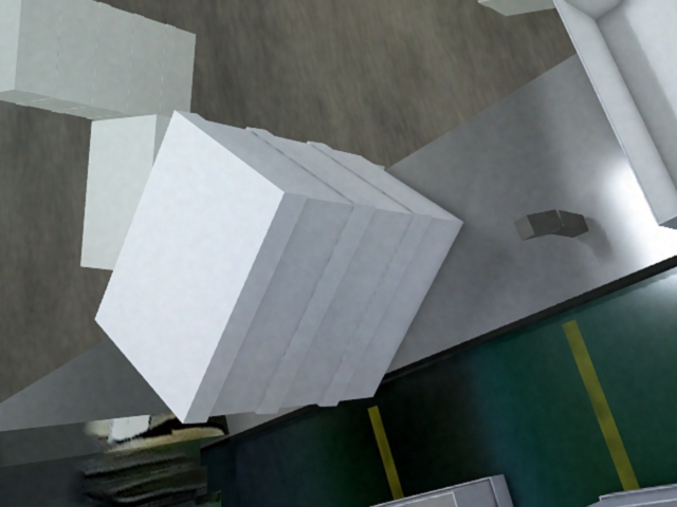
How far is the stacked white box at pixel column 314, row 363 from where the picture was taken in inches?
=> Roughly 42.9 inches.
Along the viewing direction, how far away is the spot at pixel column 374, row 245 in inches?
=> Somewhere near 41.0 inches.
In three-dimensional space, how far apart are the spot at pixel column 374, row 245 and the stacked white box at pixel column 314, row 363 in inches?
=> It comes to 7.2 inches.
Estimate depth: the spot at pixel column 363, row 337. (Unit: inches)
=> It's about 44.4 inches away.
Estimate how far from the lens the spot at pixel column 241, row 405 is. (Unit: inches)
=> Its depth is about 40.5 inches.
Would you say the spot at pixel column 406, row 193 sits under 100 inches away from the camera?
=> Yes.
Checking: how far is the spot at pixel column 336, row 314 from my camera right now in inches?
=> Depth: 41.9 inches.
